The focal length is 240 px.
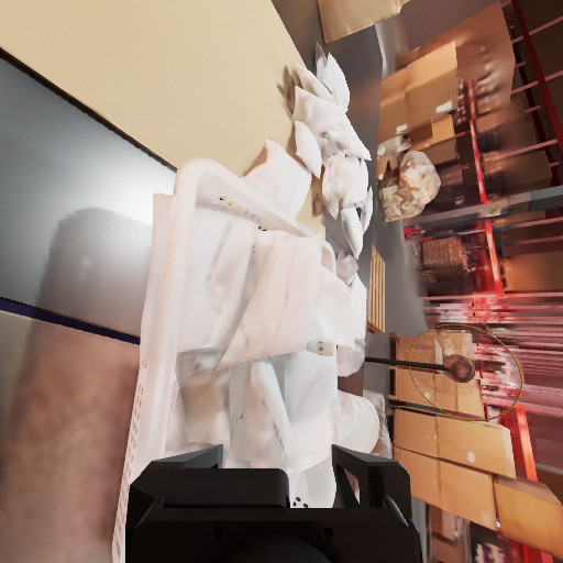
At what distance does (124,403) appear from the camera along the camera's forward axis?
246 millimetres

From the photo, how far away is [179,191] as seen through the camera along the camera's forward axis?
0.193m

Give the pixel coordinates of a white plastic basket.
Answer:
(200, 184)

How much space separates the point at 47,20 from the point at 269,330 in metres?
0.347

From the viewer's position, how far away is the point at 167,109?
304mm

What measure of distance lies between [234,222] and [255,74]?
1.247 feet

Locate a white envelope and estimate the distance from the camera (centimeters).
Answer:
[291, 271], 27.5 centimeters

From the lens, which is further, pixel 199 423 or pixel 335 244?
pixel 335 244

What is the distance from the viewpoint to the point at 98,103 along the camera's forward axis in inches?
9.50

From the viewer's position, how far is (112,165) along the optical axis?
0.832 feet

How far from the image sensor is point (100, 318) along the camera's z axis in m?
0.235

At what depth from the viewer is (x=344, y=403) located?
1.864ft

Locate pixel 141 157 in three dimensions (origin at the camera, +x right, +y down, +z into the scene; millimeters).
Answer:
(-162, -143, 278)

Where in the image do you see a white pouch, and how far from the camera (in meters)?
[265, 438], 0.214 meters

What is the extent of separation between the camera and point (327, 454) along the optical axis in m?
0.319

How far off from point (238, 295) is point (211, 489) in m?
0.165

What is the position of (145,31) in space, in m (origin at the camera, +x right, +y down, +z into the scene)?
(-0.164, -0.302, 0.290)

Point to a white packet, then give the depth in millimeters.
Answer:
(313, 153), 552 millimeters

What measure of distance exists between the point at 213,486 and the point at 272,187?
0.421 m

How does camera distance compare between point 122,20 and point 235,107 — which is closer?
point 122,20

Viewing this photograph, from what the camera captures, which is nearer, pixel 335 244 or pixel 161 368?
pixel 161 368
